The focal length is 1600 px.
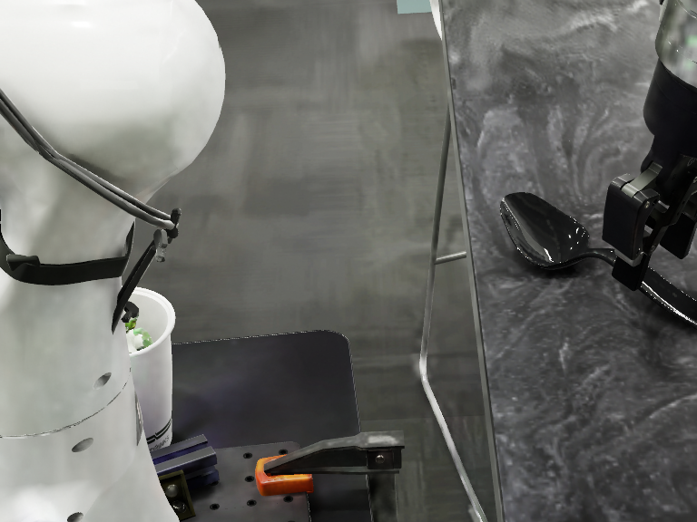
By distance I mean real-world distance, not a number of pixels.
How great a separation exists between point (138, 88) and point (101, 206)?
0.239ft

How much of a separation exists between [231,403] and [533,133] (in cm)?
36.5

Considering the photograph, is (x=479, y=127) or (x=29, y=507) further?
(x=479, y=127)

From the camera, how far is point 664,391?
105.4 cm

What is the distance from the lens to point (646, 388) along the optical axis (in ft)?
3.471

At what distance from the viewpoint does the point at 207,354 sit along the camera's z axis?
4.137 feet

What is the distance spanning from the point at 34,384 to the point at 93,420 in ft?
0.155

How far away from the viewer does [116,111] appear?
0.766 m

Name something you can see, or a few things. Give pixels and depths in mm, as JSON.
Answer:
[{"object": "black spoon", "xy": [527, 219], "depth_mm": 1206}]

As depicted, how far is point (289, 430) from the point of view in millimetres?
1175

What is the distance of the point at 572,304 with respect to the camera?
1.145 metres

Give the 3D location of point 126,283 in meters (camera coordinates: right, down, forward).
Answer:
(-0.122, 0.012, 0.880)

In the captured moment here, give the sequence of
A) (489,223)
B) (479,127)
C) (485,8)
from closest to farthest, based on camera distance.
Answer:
(489,223) → (479,127) → (485,8)

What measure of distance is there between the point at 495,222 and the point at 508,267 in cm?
6.6

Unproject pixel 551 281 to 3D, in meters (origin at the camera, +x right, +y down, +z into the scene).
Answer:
(0.149, 0.015, 1.172)

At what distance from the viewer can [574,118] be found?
4.547ft

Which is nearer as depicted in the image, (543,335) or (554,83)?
(543,335)

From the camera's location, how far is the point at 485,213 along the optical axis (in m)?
1.258
